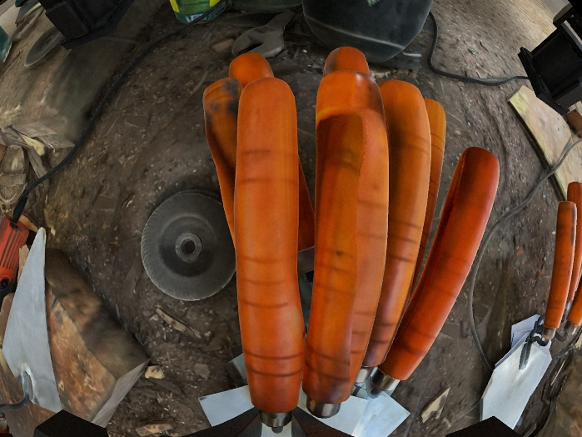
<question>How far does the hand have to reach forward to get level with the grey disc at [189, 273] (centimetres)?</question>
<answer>7.8 cm</answer>
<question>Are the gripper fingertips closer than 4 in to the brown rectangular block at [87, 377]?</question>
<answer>no</answer>
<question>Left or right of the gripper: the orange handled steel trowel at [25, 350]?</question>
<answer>left</answer>
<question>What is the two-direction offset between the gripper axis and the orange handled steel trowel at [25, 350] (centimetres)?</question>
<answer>26.6 cm left, 1.1 cm down</answer>
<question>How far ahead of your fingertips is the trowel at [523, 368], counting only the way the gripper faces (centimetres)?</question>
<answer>6.6 cm</answer>
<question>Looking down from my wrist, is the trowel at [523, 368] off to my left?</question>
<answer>no</answer>
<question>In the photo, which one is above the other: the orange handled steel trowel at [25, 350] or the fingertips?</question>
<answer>the orange handled steel trowel at [25, 350]</answer>
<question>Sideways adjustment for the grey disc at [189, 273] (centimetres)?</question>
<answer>8.0 cm left</answer>
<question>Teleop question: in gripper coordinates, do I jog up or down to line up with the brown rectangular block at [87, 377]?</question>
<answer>down</answer>
